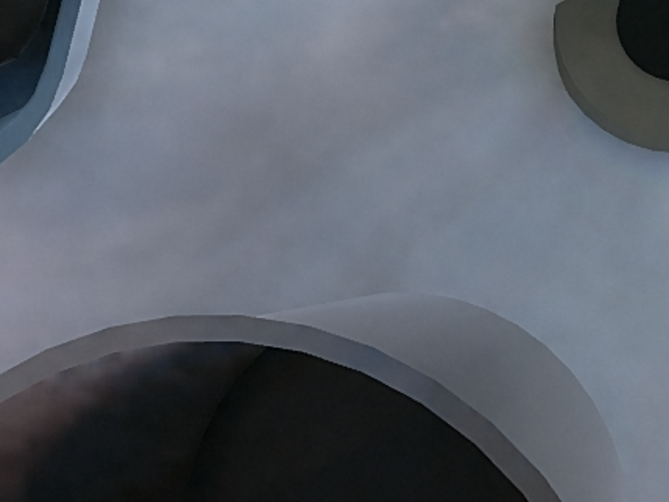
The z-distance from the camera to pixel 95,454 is 5.5 inches.
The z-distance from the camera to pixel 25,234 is 8.2 inches.
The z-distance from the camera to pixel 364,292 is 9.7 inches.
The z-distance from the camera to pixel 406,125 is 9.6 inches.
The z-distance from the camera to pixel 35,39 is 6.4 inches.
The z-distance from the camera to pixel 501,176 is 9.9 inches.
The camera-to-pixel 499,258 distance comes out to 9.8 inches.
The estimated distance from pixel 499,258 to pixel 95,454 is 5.4 inches.
